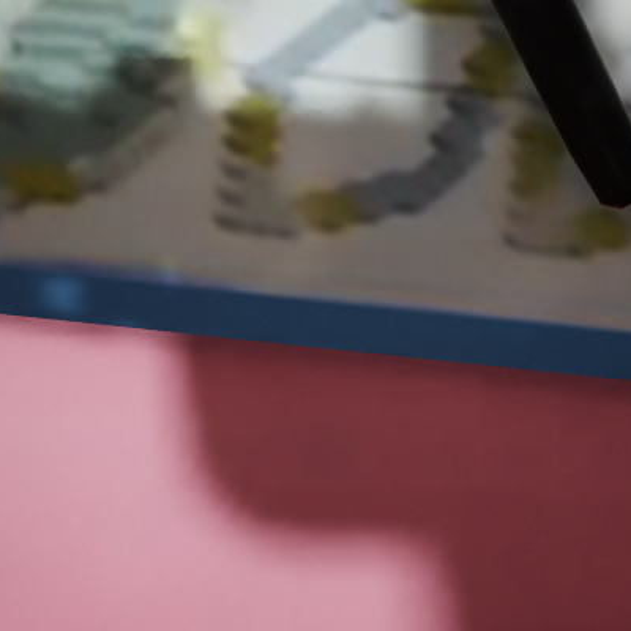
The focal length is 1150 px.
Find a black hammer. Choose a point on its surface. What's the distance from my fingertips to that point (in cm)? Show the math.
Where the fingertips would meet: at (404, 190), depth ≈ 10.3 cm
Black hammer: at (582, 81), depth ≈ 16.9 cm
Ahead = object depth − fingertip depth = 16.9 − 10.3 = 6.6 cm
Right of the fingertips ≈ 2.8 cm
Down from the fingertips ≈ -2.3 cm
Total distance = √(ahead² + right² + down²) = √(6.6² + 2.8² + (-2.3)²) = 7.5 cm
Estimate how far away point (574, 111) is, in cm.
17.0
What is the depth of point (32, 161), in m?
0.182
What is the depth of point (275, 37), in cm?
18.3
